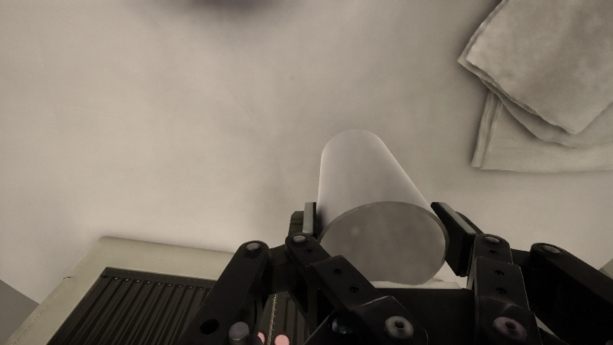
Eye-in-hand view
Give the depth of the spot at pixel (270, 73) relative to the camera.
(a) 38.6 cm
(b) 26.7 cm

b

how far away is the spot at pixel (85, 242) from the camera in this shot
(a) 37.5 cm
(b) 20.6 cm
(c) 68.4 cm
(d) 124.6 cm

a

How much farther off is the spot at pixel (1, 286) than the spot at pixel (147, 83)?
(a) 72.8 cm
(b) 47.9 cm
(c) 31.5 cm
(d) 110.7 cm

c

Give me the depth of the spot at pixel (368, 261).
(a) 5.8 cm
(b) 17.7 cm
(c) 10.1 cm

b

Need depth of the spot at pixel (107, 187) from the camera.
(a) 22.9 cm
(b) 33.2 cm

b

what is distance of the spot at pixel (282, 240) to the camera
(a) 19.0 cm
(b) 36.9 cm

b

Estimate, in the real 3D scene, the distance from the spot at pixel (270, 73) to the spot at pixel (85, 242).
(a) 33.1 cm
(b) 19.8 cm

a

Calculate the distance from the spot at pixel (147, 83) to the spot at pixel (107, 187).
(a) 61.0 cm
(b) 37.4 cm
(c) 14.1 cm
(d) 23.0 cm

c

